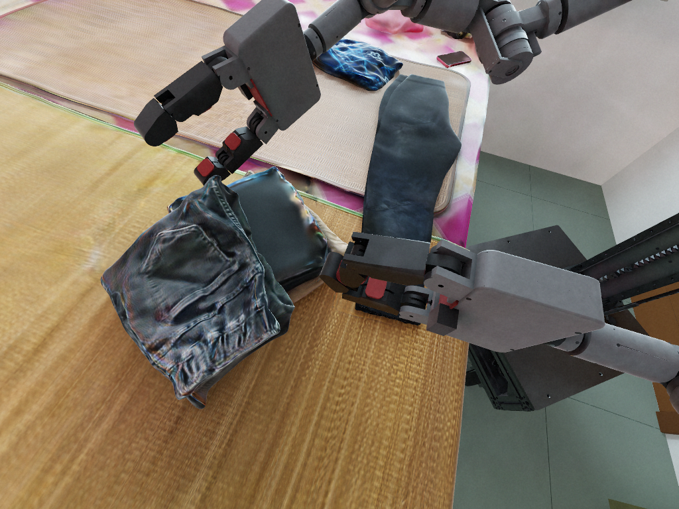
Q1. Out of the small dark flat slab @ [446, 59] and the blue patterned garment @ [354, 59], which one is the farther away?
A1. the small dark flat slab

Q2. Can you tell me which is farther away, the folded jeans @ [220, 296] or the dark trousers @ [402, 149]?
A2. the dark trousers

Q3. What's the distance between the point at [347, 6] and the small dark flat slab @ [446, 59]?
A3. approximately 887 millimeters

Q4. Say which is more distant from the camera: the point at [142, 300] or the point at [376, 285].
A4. the point at [142, 300]

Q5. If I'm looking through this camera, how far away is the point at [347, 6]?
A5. approximately 454 millimeters

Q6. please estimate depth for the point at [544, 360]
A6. approximately 782 millimeters

